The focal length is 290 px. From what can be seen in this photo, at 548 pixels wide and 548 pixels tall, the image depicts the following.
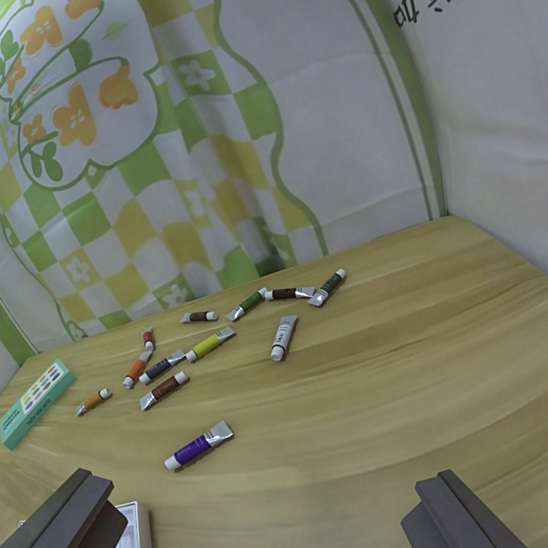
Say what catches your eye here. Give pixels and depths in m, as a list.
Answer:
- teal watercolor paint box (22, 420): 0.273 m
- navy blue paint tube (159, 367): 0.309 m
- green paint tube (257, 298): 0.370 m
- purple watercolor tube (197, 448): 0.196 m
- black watercolor tube (301, 292): 0.346 m
- yellow-green watercolor tube (214, 340): 0.322 m

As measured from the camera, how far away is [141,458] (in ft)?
0.688

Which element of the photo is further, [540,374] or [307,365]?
[307,365]

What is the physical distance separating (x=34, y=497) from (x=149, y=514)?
19.1cm

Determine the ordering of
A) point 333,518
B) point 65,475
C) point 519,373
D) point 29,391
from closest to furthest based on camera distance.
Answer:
point 333,518 → point 519,373 → point 65,475 → point 29,391

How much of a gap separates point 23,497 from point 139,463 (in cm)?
20.4

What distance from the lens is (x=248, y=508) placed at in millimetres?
150

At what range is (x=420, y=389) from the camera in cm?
18.7

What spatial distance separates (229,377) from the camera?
0.900 ft

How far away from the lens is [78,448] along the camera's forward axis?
23.5 cm

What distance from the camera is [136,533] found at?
128 millimetres

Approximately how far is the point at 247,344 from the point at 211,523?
193mm

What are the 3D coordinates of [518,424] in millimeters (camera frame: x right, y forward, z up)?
(167, 124, -100)

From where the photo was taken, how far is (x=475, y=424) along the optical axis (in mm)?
143

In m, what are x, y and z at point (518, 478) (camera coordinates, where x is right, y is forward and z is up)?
(0.151, 0.095, -0.122)

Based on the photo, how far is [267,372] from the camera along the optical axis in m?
0.263

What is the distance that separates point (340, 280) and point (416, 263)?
0.099 metres

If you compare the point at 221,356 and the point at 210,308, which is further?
the point at 210,308
